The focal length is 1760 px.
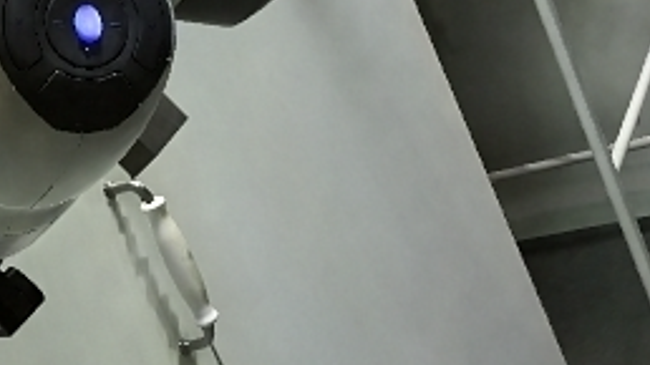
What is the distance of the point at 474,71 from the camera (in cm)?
254.2

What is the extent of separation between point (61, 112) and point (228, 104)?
78.0 centimetres

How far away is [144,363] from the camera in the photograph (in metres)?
1.210

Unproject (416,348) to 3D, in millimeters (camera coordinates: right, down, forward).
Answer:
(82, 149, 1608)

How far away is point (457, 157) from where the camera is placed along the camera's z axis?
1797mm

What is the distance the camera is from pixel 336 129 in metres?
1.561

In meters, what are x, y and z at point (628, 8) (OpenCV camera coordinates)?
(0.409, -0.236, 2.419)

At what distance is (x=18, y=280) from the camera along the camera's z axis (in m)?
0.850

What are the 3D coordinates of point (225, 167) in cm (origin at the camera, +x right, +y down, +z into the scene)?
(-7.7, -1.2, 136.9)

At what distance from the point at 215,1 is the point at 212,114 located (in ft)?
2.132

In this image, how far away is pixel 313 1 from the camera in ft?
5.180

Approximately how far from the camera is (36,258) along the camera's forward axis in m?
1.123

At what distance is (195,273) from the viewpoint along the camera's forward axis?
1.220 m

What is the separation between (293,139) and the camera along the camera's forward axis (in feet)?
4.864
